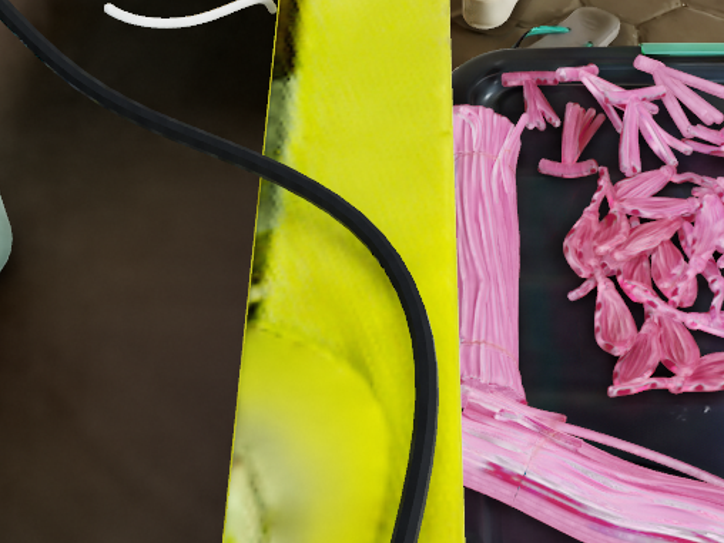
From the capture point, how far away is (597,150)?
3.879 feet

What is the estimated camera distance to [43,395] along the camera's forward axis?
63.8 centimetres

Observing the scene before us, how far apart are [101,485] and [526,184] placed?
63.5cm

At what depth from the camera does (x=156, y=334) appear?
0.661 meters

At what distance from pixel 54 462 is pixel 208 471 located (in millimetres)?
73

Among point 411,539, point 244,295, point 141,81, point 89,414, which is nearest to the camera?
point 411,539

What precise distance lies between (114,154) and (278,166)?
0.294 meters

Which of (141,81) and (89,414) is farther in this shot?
(141,81)

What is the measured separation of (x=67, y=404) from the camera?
0.634m

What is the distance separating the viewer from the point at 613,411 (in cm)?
98.6

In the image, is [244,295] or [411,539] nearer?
[411,539]

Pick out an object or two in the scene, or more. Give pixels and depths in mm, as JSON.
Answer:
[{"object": "pink splayed strands", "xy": [535, 97], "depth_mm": 1210}]

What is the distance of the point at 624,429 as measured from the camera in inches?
38.38

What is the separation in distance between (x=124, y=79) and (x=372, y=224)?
0.374 m

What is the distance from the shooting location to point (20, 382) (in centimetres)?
64.3

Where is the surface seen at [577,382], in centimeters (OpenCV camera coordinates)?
(16.8, 8.7, 101.0)

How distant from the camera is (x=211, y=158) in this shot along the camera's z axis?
746 millimetres

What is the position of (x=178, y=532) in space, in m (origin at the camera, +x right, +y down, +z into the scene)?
(-0.082, 0.117, 0.585)
